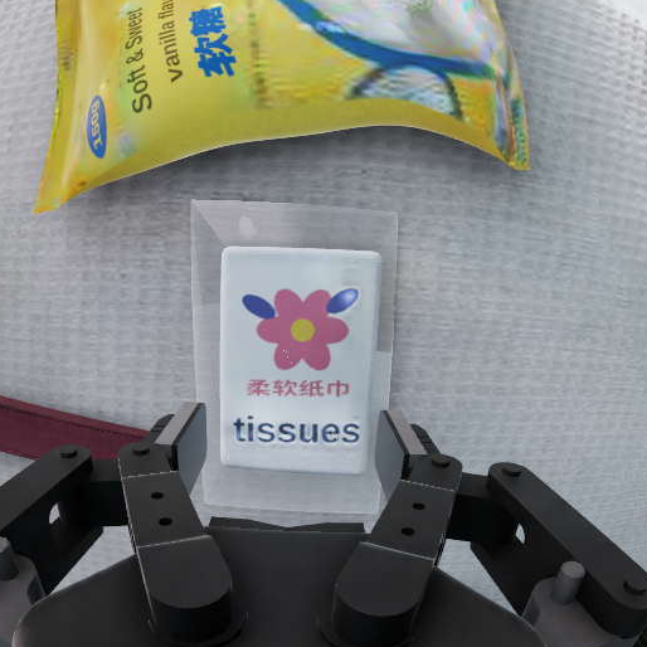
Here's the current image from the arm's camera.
- How far off is the folding fan at <6, 423> from the white packet at <322, 315>? Report lengths in centimetres.
- That's roughly 19.0 centimetres.
- Estimate the camera's range to the folding fan at <6, 423>. Report lengths in centimetres.
- About 20.5 centimetres from the camera.
- Depth to the white packet at <322, 315>, please. Report lengths in centimetres.
- 19.2 centimetres, roughly.
- Check if the point at <195, 64> is closer to camera than the point at <575, 441>.
- Yep
- Would you say the point at <130, 220> is behind the point at <209, 122>, depth-wise, from the camera's view?
- Yep
